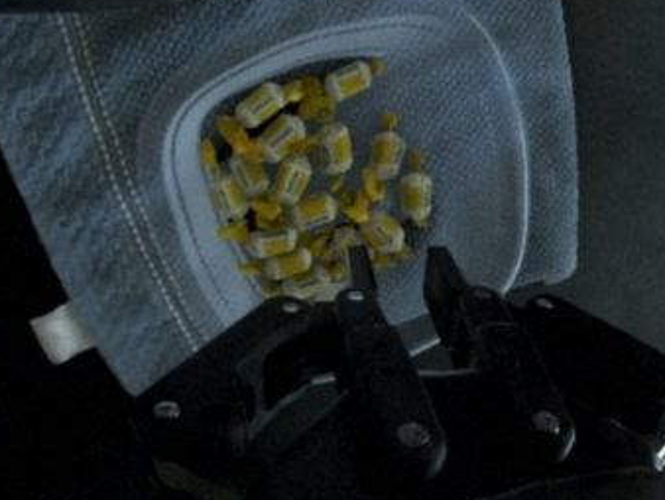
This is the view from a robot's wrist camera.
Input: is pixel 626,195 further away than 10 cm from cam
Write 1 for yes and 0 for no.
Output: 1
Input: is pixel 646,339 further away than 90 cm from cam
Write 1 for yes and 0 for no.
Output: 0
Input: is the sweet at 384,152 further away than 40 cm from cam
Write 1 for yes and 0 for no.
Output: 0
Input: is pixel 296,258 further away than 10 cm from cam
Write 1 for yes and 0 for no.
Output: 1
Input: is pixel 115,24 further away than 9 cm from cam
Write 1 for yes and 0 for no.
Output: 1
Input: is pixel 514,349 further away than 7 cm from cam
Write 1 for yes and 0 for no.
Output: 1
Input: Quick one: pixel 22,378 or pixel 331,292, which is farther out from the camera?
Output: pixel 22,378
